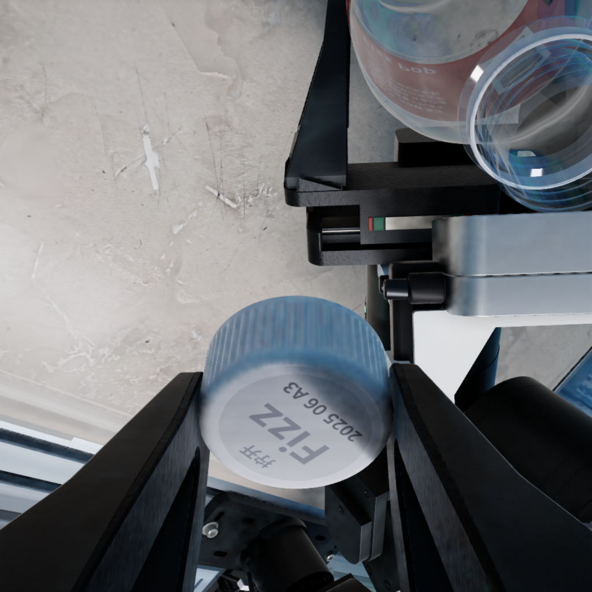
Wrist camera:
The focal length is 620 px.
[INFO] closer to camera (the spot at pixel (x=167, y=121) vs the white bottle cap at pixel (x=282, y=402)): the white bottle cap at pixel (x=282, y=402)
[INFO] closer to camera (the spot at pixel (x=43, y=228) vs the spot at pixel (x=235, y=269)): the spot at pixel (x=43, y=228)
[INFO] closer to camera (the spot at pixel (x=161, y=488) vs the spot at pixel (x=26, y=228)): the spot at pixel (x=161, y=488)
